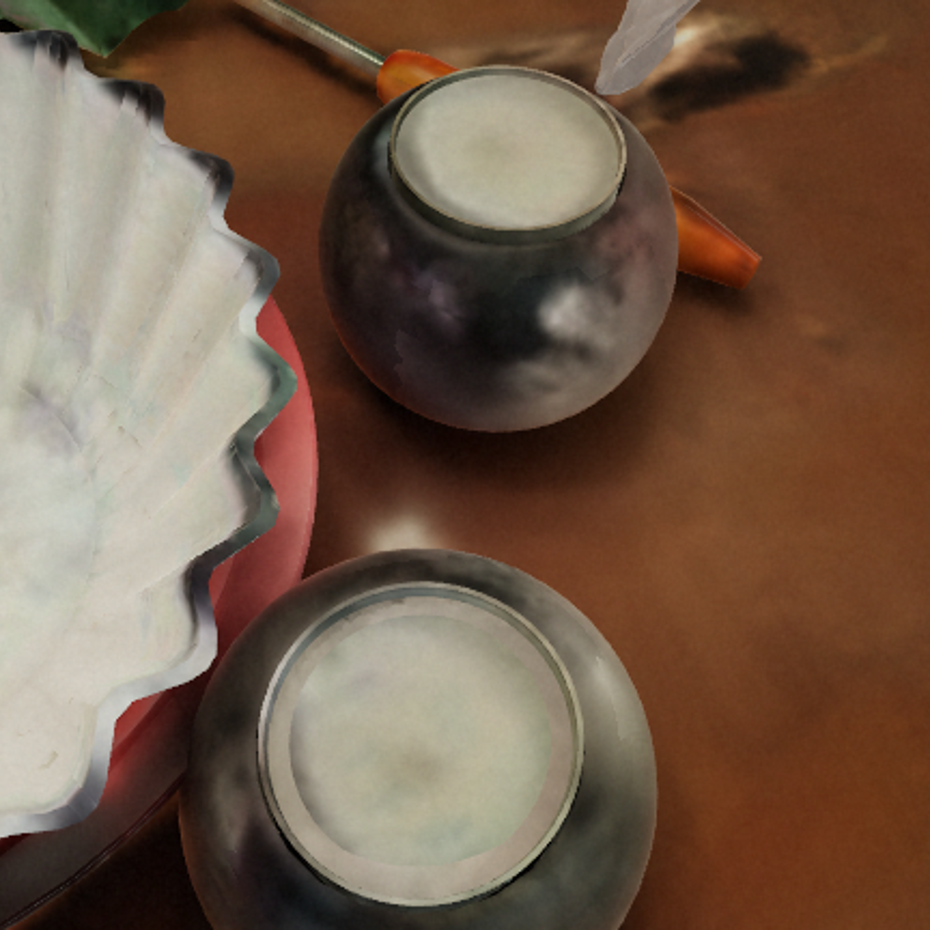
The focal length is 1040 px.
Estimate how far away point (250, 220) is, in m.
0.243
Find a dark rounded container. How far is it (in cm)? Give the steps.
Pixel: (407, 713)
Opposite edges: (286, 835), (557, 654)
Span in the image = sqrt((557 - 286)^2 + (835 - 654)^2) = 326 px
Actual span: about 4.0 cm
Depth = focal length * actual span / span in the image = 1040 * 4.0 / 326 = 12.8 cm
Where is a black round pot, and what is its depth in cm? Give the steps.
Pixel: (403, 274)
Opposite edges: (318, 243), (675, 275)
Span in the image = sqrt((675 - 318)^2 + (275 - 243)^2) = 358 px
Actual span: about 6.5 cm
Depth = focal length * actual span / span in the image = 1040 * 6.5 / 358 = 18.9 cm
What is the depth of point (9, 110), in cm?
17.3
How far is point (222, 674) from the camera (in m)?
0.141
